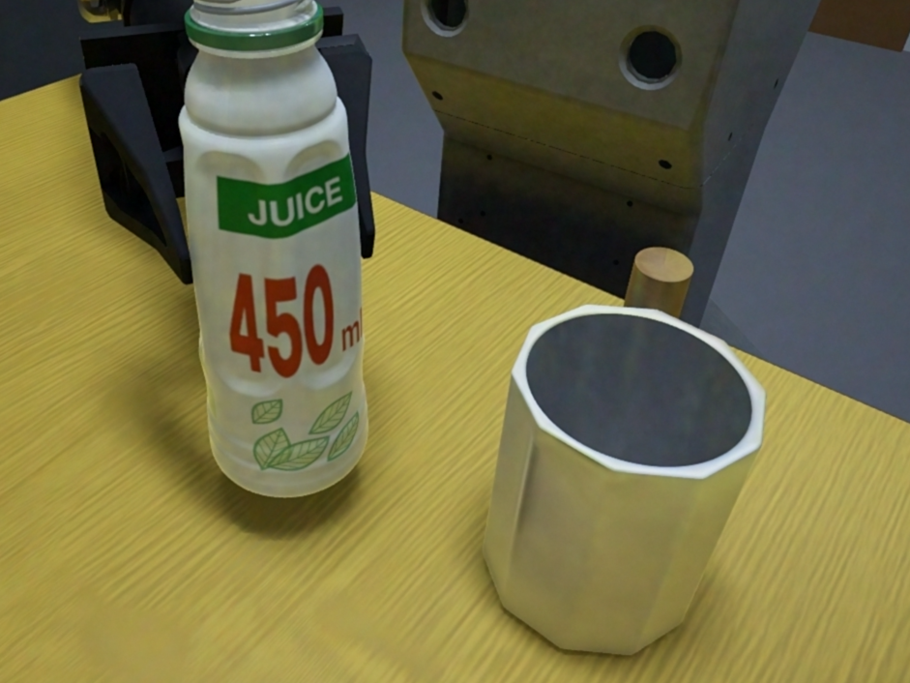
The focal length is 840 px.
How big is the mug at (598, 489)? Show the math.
Real span ≈ 13.9 cm
Opposite edges: (535, 630), (681, 308)
Span in the image = √((681 - 535)² + (630 - 308)²) = 354 px
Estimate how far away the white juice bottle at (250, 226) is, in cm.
27.3
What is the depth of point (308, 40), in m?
0.24
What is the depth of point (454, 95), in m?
0.52
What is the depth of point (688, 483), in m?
0.25
